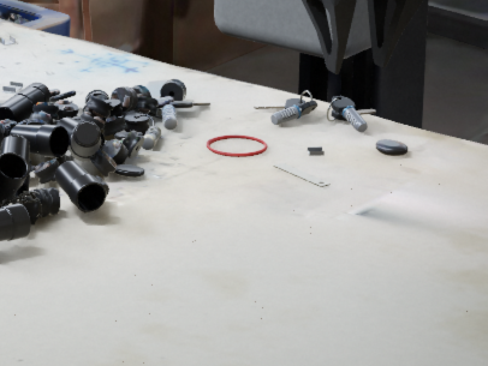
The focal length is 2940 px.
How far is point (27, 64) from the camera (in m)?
2.553
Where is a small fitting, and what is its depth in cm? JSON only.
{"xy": [129, 97], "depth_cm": 239.1}
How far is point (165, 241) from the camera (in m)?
2.153
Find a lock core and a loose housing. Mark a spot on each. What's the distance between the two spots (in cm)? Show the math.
Lock core: pixel (344, 106), depth ≈ 240.1 cm
Loose housing: pixel (81, 142), depth ≈ 226.2 cm
Gap in the image plane ≈ 21.6 cm
Depth gap = 240.1 - 226.2 = 13.9 cm
Total distance = √(gap in the image plane² + depth gap²) = √(21.6² + 13.9²) = 25.7 cm
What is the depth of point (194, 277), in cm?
208.7
